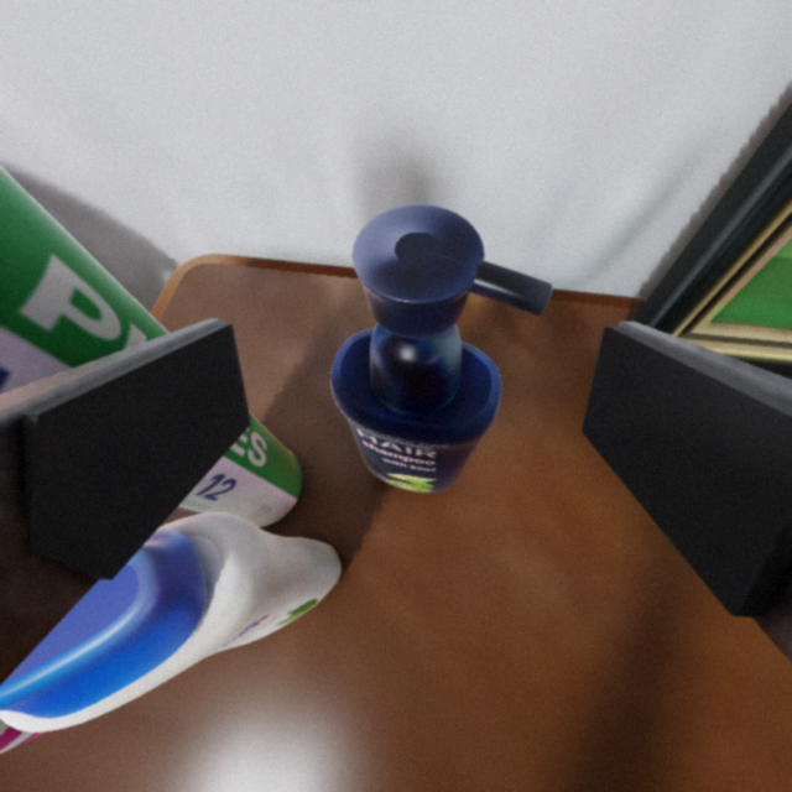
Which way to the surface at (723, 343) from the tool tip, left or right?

right

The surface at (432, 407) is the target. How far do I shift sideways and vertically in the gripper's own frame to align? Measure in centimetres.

0.7 cm right, then 3.0 cm down

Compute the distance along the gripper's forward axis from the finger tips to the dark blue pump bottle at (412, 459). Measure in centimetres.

about 7.8 cm

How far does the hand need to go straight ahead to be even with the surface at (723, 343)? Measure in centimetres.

about 24.0 cm

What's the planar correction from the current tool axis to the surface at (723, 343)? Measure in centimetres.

26.6 cm right, then 5.3 cm down

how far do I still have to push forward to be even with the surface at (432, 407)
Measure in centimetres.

about 4.6 cm

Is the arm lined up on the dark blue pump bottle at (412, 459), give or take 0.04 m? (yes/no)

no

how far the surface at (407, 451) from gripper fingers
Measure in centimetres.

about 9.7 cm

